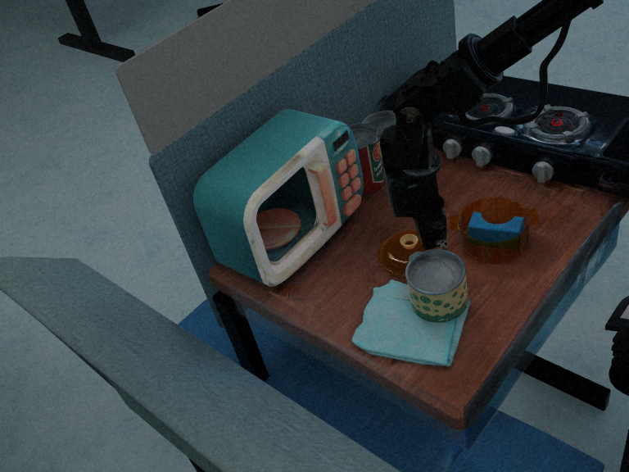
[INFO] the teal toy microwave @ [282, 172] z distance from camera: 0.780 m
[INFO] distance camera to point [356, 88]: 1.037 m
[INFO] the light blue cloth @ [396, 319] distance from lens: 0.766 m
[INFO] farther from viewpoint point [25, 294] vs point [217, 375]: point [25, 294]
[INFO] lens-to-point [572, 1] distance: 0.492 m
